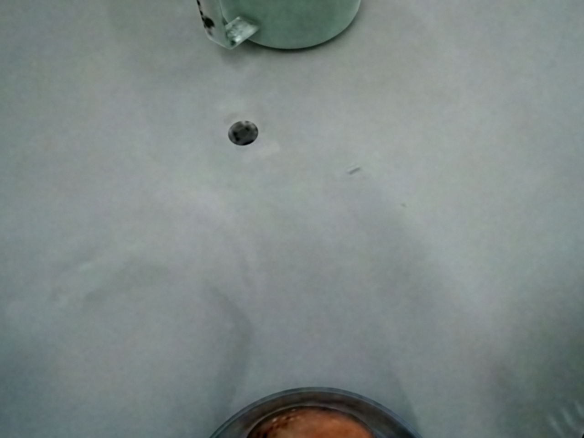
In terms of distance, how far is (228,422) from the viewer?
156 millimetres

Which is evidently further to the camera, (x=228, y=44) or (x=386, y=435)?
(x=228, y=44)

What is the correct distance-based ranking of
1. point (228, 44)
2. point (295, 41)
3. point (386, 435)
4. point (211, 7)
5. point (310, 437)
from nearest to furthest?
1. point (310, 437)
2. point (386, 435)
3. point (211, 7)
4. point (228, 44)
5. point (295, 41)

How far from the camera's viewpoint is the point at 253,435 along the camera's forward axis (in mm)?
162

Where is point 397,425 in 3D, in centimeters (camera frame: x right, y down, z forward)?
(4.1, 8.1, 15.7)

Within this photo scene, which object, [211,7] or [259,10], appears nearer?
[211,7]

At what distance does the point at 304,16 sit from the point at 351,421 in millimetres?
243

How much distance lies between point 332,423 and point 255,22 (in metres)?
0.252

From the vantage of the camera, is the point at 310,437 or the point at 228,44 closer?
the point at 310,437

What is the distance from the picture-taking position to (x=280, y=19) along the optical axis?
0.886 feet

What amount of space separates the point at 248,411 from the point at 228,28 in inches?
9.34

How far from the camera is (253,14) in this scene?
0.892ft

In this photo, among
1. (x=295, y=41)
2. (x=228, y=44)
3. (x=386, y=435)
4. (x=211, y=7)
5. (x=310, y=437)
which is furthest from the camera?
(x=295, y=41)

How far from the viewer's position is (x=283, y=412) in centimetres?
16.5

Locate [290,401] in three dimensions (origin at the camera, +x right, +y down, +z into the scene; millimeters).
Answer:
(-1, 76, 166)

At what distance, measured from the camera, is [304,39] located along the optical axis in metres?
0.290

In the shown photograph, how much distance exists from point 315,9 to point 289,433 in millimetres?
248

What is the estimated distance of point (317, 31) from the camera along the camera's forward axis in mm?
286

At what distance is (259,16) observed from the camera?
27.2 centimetres

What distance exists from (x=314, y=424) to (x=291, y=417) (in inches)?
0.41

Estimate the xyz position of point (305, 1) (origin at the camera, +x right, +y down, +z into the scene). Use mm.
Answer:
(8, -140, 257)

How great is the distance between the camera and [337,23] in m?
0.289
